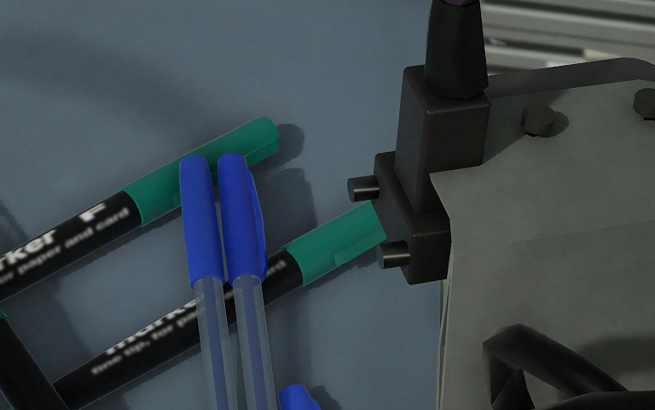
Question: How far from the camera would you say the green-capped black pen near (155, 345) is, in cm? Use a full sentence.
Answer: Judging by eye, the green-capped black pen near (155, 345) is 41.3 cm from the camera.

Question: depth from camera for the blue pen near (224, 398)
(Unit: cm) Use a full sentence.
Answer: The image puts the blue pen near (224, 398) at a depth of 40.0 cm.

Question: In this picture, how far from the camera is the surface at (610, 266), in cm? Use a full sentence.
Answer: The camera sees the surface at (610, 266) at a depth of 24.6 cm.

Question: How far back from the lens is the surface at (536, 127), in cm? Use a full sentence.
Answer: The camera's distance to the surface at (536, 127) comes out to 25.6 cm.

Question: If I'm looking through this camera, how far away is the surface at (466, 298), in cm? Use a full sentence.
Answer: Seen from the camera, the surface at (466, 298) lies at a depth of 24.1 cm.

Question: Quick sanity check: the surface at (455, 287) more than 40 cm out from the camera? Reply YES or NO.
Answer: NO

